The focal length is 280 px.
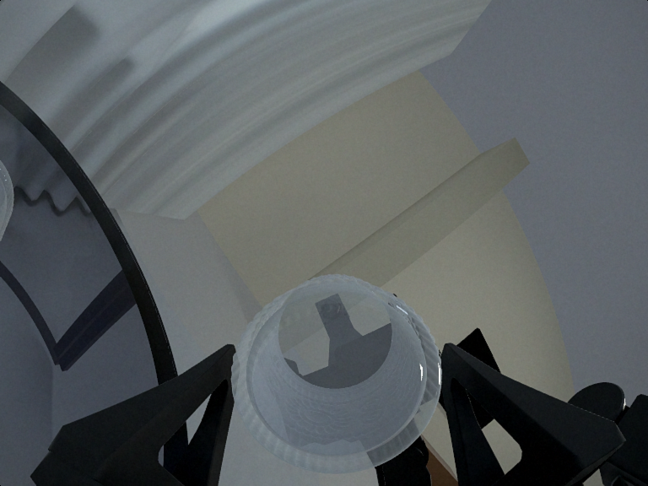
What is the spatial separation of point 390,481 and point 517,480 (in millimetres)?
245

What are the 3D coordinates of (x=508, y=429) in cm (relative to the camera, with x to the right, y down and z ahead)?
(4.9, 5.0, 5.1)

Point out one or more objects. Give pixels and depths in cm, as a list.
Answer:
- clear glass (319, 372): 7.9 cm

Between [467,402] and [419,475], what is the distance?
0.217m

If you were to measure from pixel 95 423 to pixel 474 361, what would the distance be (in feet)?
0.367

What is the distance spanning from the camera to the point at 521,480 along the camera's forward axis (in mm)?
39

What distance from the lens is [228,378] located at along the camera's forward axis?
0.094m

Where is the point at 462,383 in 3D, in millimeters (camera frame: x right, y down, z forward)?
(48, 49, 80)

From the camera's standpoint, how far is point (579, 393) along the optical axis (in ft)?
0.927

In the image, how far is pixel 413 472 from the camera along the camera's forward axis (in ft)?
0.669

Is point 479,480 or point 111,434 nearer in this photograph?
point 111,434

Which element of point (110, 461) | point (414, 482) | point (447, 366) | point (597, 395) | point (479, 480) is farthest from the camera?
point (597, 395)

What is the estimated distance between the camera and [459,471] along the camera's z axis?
0.227ft

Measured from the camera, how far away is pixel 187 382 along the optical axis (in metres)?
0.068

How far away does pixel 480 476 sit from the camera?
0.062 m

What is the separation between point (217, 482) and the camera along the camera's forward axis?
0.231 feet

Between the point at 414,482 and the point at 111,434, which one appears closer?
the point at 111,434

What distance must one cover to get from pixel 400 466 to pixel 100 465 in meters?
0.279
